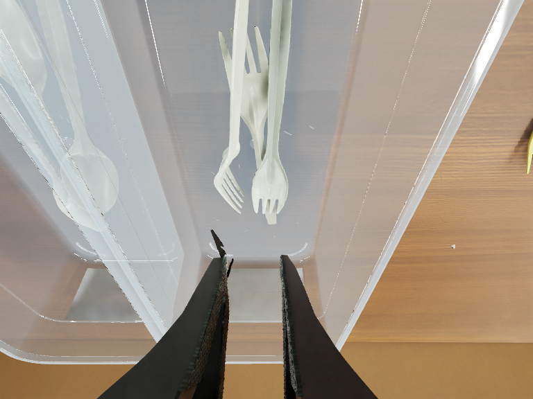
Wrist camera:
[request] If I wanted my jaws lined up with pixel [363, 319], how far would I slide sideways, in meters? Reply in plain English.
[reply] Seen from the wrist camera, pixel [363, 319] is offset from the fingertips by 0.145 m to the right.
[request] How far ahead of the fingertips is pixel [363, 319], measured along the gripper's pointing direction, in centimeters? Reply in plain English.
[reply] Measured along the approach axis, the fingertips are short of pixel [363, 319] by 13.6 cm.
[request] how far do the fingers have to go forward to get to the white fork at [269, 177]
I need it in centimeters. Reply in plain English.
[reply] In the gripper's forward direction, the gap from the tips to the white fork at [269, 177] measures 9.5 cm.
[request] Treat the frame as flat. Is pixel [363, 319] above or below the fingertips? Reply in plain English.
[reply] In the frame, pixel [363, 319] is below the fingertips.
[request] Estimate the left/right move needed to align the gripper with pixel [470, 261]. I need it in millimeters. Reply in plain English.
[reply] The sideways correction needed to align the end effector with pixel [470, 261] is 228 mm to the right.
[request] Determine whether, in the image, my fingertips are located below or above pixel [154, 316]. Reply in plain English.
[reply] The fingertips appear above pixel [154, 316] in the image.
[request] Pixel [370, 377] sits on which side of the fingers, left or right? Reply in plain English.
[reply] With the gripper as reference, pixel [370, 377] sits to the right.
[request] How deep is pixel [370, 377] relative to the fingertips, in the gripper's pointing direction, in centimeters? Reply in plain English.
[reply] Projected onto the approach axis, the distance from the fingertips to pixel [370, 377] comes to 9.2 cm.
